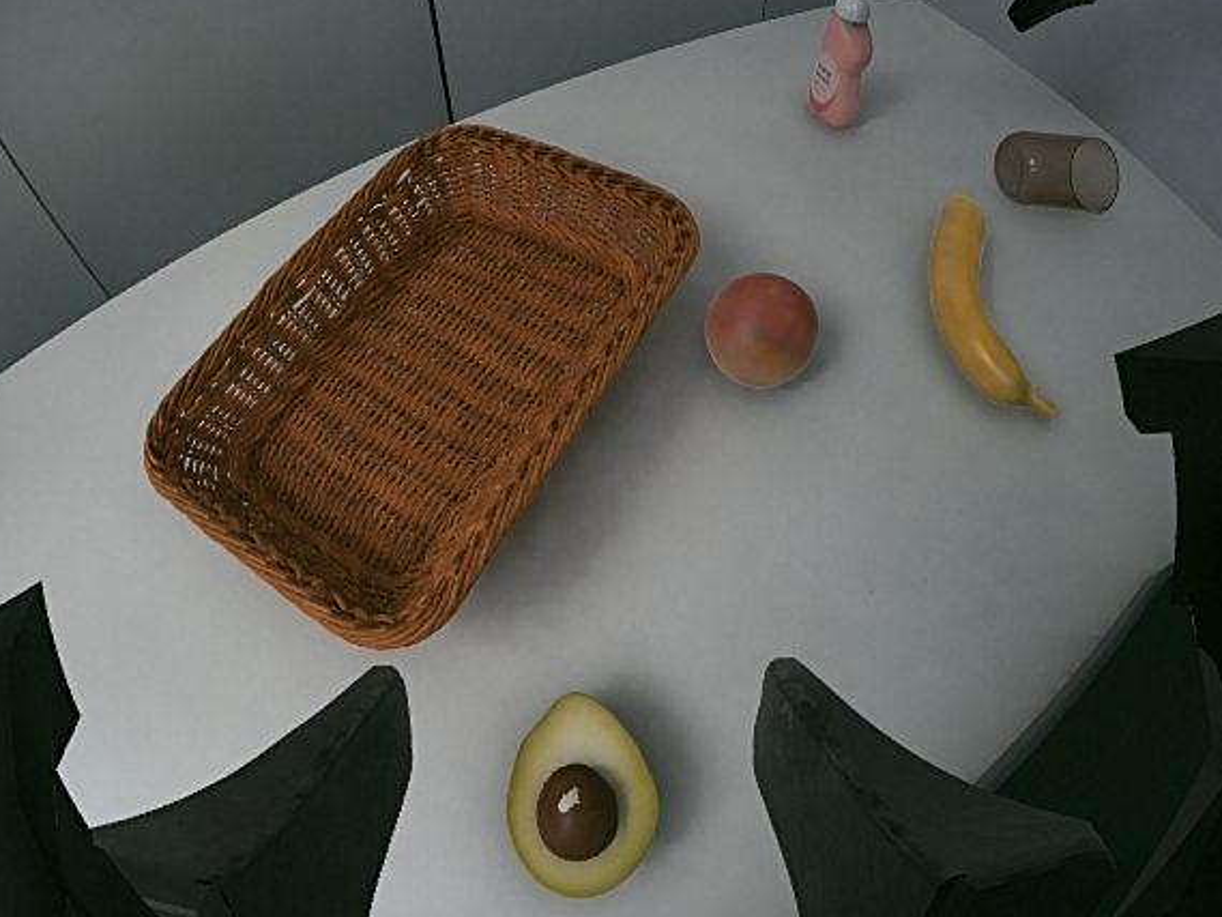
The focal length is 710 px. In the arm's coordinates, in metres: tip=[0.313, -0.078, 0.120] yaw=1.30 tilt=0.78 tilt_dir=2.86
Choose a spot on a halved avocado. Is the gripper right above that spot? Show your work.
Halved avocado: at (578, 769)
Going straight down, the gripper lands at: (583, 758)
Offset right in the image ≈ -0.002 m
Offset up in the image ≈ -0.006 m
Image right, in the arm's axes = (cos(yaw), sin(yaw)) = (cos(1.30), sin(1.30)) = (0.267, 0.964)
Image up, in the arm's axes = (-sin(yaw), cos(yaw)) = (-0.964, 0.267)
Move = offset right * image right + offset up * image up = -0.002 * (0.267, 0.964) + (-0.006) * (-0.964, 0.267) = (0.005, -0.004) m
Target = tip + move = (0.313, -0.078) + (0.005, -0.004) = (0.318, -0.082) m
Distance to move = sqrt(0.005^2 + (-0.004)^2) = 0.006 m
Lined up (within 0.02 m)? 0.006 < 0.02, so yes
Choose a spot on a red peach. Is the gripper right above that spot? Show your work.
Red peach: at (748, 321)
Going straight down, the gripper lands at: (583, 758)
Offset right in the image ≈ 0.092 m
Offset up in the image ≈ 0.211 m
Image right, in the arm's axes = (cos(yaw), sin(yaw)) = (cos(1.30), sin(1.30)) = (0.267, 0.964)
Image up, in the arm's axes = (-sin(yaw), cos(yaw)) = (-0.964, 0.267)
Move = offset right * image right + offset up * image up = 0.092 * (0.267, 0.964) + 0.211 * (-0.964, 0.267) = (-0.179, 0.145) m
Target = tip + move = (0.313, -0.078) + (-0.179, 0.145) = (0.134, 0.067) m
Distance to move = sqrt((-0.179)^2 + 0.145^2) = 0.230 m
Lined up (within 0.02 m)? 0.230 >= 0.02, so no
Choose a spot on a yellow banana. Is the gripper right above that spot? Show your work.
Yellow banana: at (954, 312)
Going straight down, the gripper lands at: (583, 758)
Offset right in the image ≈ 0.237 m
Offset up in the image ≈ 0.237 m
Image right, in the arm's axes = (cos(yaw), sin(yaw)) = (cos(1.30), sin(1.30)) = (0.267, 0.964)
Image up, in the arm's axes = (-sin(yaw), cos(yaw)) = (-0.964, 0.267)
Move = offset right * image right + offset up * image up = 0.237 * (0.267, 0.964) + 0.237 * (-0.964, 0.267) = (-0.165, 0.292) m
Target = tip + move = (0.313, -0.078) + (-0.165, 0.292) = (0.148, 0.214) m
Distance to move = sqrt((-0.165)^2 + 0.292^2) = 0.335 m
Lined up (within 0.02 m)? 0.335 >= 0.02, so no
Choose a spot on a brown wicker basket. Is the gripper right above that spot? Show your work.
Brown wicker basket: at (389, 585)
Going straight down, the gripper lands at: (583, 758)
Offset right in the image ≈ -0.090 m
Offset up in the image ≈ 0.080 m
Image right, in the arm's axes = (cos(yaw), sin(yaw)) = (cos(1.30), sin(1.30)) = (0.267, 0.964)
Image up, in the arm's axes = (-sin(yaw), cos(yaw)) = (-0.964, 0.267)
Move = offset right * image right + offset up * image up = -0.090 * (0.267, 0.964) + 0.080 * (-0.964, 0.267) = (-0.101, -0.065) m
Target = tip + move = (0.313, -0.078) + (-0.101, -0.065) = (0.212, -0.143) m
Distance to move = sqrt((-0.101)^2 + (-0.065)^2) = 0.120 m
Lined up (within 0.02 m)? 0.120 >= 0.02, so no
